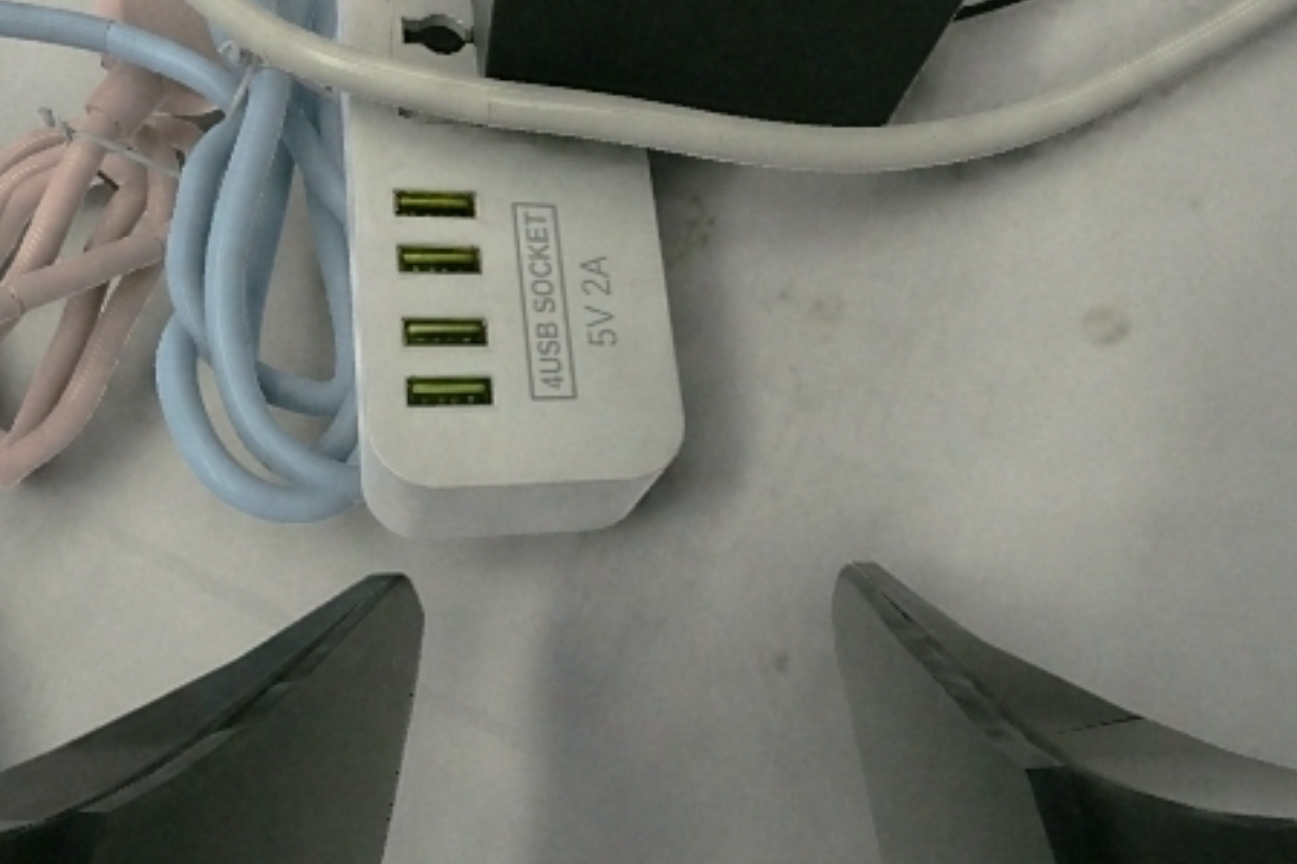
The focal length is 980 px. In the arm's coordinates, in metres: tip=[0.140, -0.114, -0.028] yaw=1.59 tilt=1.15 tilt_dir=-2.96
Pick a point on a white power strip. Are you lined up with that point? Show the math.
White power strip: pixel (463, 420)
Where the gripper would land if lowered straight down: (700, 585)
Offset right in the image ≈ -0.020 m
Offset up in the image ≈ 0.022 m
Image right, in the arm's axes = (cos(yaw), sin(yaw)) = (cos(1.59), sin(1.59)) = (-0.019, 1.000)
Image up, in the arm's axes = (-sin(yaw), cos(yaw)) = (-1.000, -0.019)
Move = offset right · image right + offset up · image up = -0.020 · (-0.019, 1.000) + 0.022 · (-1.000, -0.019) = (-0.022, -0.020) m
New position = tip + move = (0.140, -0.114) + (-0.022, -0.020) = (0.118, -0.134) m
Distance to move = √((-0.022)² + (-0.020)²) = 0.030 m
Lined up (within 0.02 m)? 0.030 ≥ 0.02, so no
